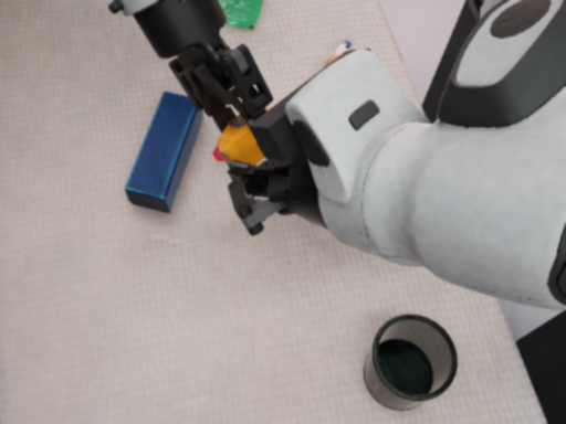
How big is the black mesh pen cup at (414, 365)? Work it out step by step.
Real size: about 8.5 cm
Opposite edges: (372, 348), (451, 381)
Apparent size = sqrt((451 - 372)^2 + (381 - 348)^2) = 86 px
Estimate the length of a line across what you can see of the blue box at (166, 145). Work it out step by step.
Real size: about 16.0 cm
Opposite edges: (144, 207), (185, 96)
Apparent size = sqrt((185 - 144)^2 + (207 - 96)^2) = 118 px
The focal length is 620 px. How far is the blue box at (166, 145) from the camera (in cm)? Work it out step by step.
Distance = focal length * real size / apparent size = 620 * 16.0 / 118 = 84.1 cm
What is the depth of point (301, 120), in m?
0.362
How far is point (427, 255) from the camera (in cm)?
32.2
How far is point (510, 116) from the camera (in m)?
0.298
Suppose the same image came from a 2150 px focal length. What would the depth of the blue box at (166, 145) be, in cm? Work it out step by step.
Distance = focal length * real size / apparent size = 2150 * 16.0 / 118 = 291.5 cm
